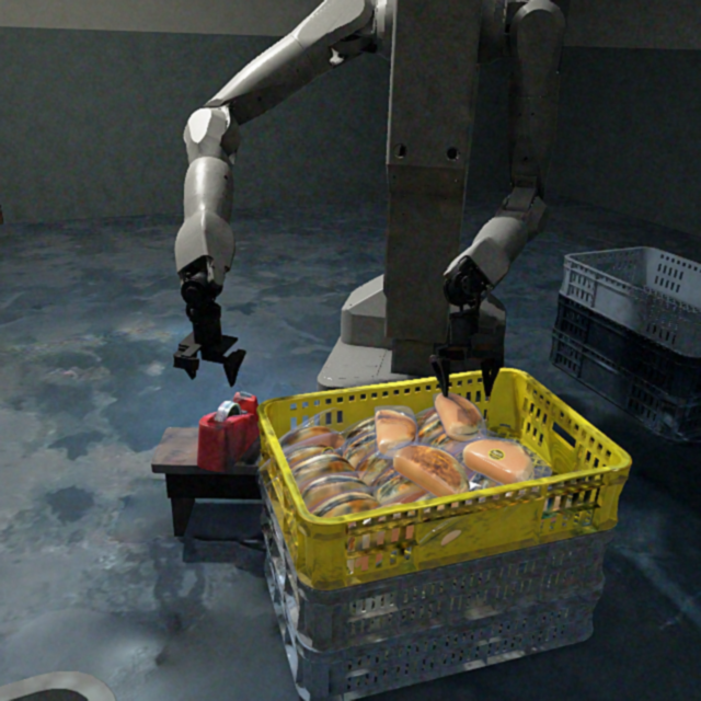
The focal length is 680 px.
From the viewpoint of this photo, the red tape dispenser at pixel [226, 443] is 4.8 feet away.
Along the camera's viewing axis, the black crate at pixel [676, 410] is 6.8 feet out.
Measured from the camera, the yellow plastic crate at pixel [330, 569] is 3.6 feet away.
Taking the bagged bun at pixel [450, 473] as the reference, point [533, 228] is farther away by 1.4 feet.
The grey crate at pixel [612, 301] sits 7.3 feet from the camera.
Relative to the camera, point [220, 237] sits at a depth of 4.5 feet.
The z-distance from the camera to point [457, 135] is 5.0 feet.
